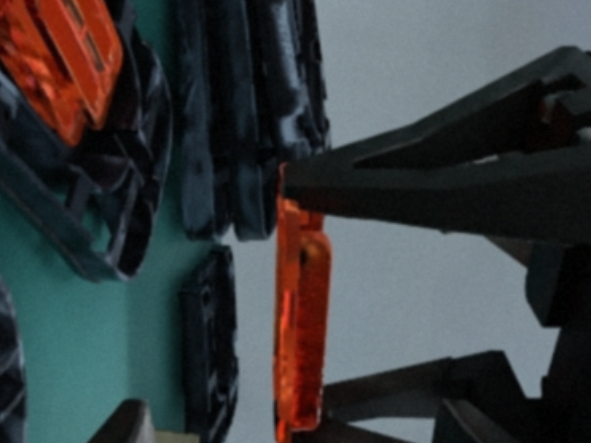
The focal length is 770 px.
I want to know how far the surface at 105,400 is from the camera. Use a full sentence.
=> The distance from the camera to the surface at 105,400 is 38.6 cm.
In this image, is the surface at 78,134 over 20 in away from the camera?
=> No
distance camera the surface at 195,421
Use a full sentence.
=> The surface at 195,421 has a depth from the camera of 51.8 cm.
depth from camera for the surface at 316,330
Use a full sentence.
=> Measured from the camera, the surface at 316,330 is 17.5 cm away.
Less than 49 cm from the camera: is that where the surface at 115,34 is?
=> Yes
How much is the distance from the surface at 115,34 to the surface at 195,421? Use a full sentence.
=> The surface at 115,34 and the surface at 195,421 sit about 31.3 cm from each other.
